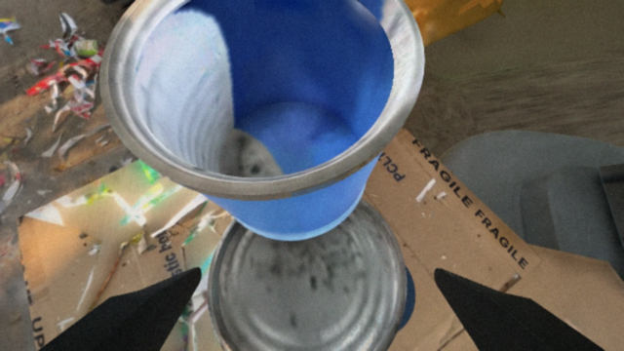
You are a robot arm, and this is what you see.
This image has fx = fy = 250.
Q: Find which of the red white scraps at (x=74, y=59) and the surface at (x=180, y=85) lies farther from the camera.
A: the red white scraps at (x=74, y=59)
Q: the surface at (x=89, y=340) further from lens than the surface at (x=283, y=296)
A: no
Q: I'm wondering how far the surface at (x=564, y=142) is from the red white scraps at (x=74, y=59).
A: ~171.2 centimetres
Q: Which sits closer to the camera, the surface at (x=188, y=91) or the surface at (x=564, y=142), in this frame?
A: the surface at (x=188, y=91)
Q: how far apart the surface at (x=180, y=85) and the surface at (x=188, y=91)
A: ~0.4 centimetres
